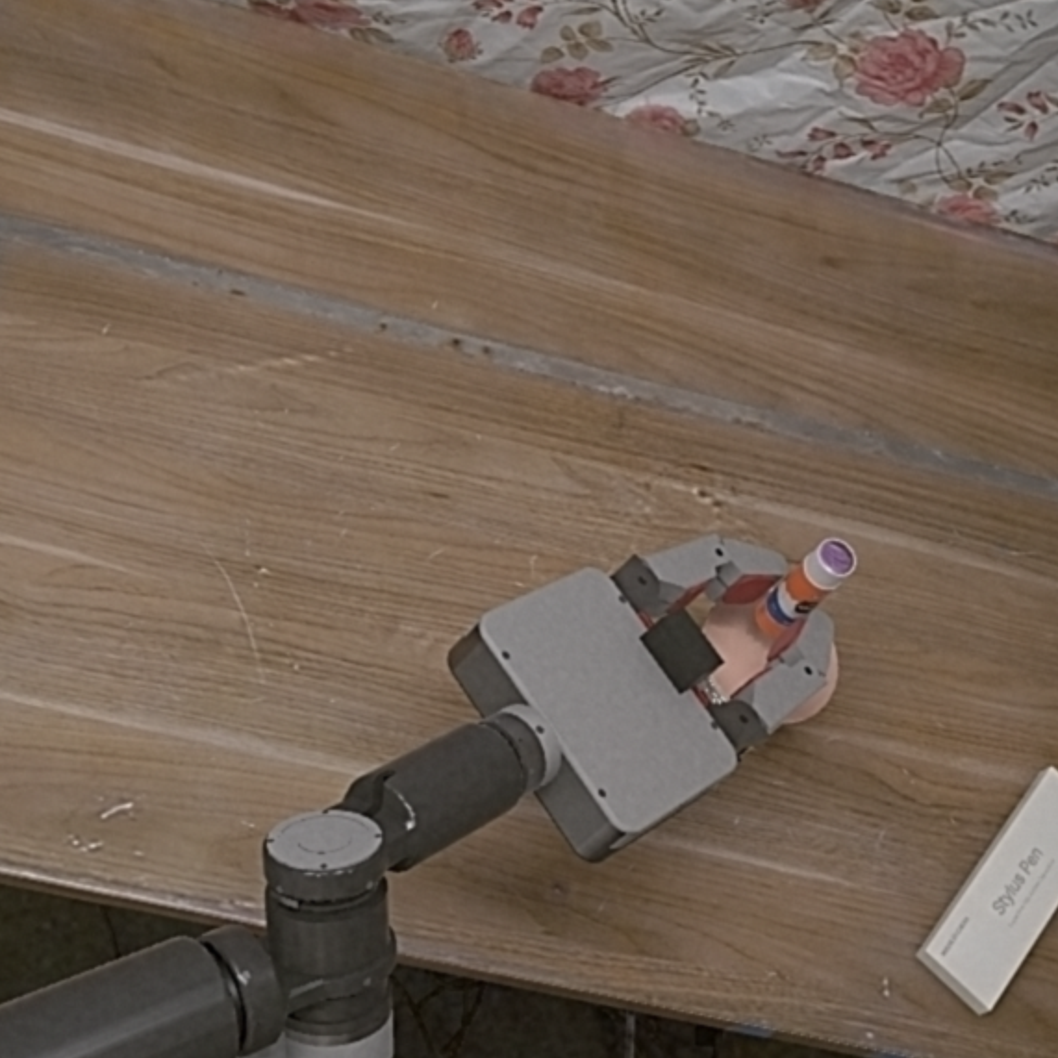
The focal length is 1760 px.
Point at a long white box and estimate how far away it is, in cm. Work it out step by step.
Pixel: (992, 916)
Opposite edges: (977, 865), (1052, 915)
Apparent span = √((1052 - 977)² + (915 - 865)²) = 90 px
Actual span ≈ 6.3 cm
Distance = focal length · actual span / apparent span = 1760 · 6.3 / 90 = 123.2 cm
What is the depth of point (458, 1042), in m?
1.97
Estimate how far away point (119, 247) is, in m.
1.31
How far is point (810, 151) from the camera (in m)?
1.53
